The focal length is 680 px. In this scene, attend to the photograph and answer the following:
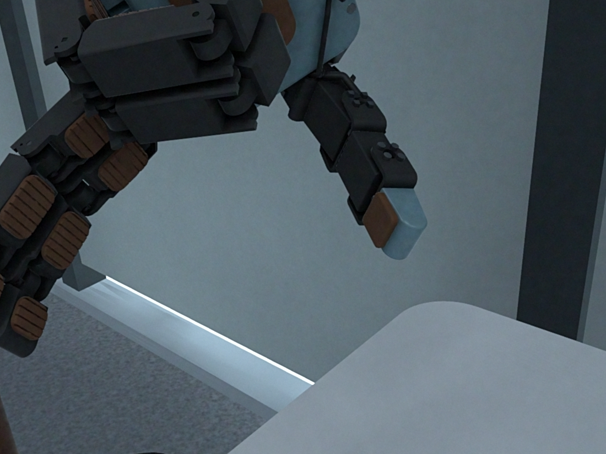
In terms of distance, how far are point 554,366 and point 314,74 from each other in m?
0.259

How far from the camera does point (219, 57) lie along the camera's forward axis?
0.227m

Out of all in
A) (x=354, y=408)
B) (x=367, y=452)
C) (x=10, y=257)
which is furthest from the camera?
(x=354, y=408)

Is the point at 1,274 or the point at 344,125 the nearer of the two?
the point at 1,274

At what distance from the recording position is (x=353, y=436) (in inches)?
15.69

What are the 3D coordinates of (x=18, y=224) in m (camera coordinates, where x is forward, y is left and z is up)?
(0.274, 0.116, 0.001)

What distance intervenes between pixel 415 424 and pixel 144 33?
28.7cm

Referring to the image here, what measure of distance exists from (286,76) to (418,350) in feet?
0.765

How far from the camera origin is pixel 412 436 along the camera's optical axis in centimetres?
39.7

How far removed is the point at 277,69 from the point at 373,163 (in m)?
0.072

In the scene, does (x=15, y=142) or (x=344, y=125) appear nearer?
(x=15, y=142)

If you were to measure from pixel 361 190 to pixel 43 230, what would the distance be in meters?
0.140

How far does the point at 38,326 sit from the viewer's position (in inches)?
11.25

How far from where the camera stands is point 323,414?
417 millimetres

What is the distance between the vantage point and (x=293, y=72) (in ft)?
1.060

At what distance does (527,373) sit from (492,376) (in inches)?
0.91

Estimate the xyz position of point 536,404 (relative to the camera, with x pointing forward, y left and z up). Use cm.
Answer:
(41.6, -14.2, -10.8)

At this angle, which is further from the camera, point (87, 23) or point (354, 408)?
point (354, 408)

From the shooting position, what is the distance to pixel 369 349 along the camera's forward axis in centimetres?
47.5

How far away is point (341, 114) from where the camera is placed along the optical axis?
1.048ft

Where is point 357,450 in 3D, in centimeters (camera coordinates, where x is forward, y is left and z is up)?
(38.8, -3.1, -12.9)

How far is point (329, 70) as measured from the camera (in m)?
0.350

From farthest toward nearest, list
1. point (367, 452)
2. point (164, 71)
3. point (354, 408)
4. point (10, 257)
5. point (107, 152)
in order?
point (354, 408)
point (367, 452)
point (107, 152)
point (10, 257)
point (164, 71)
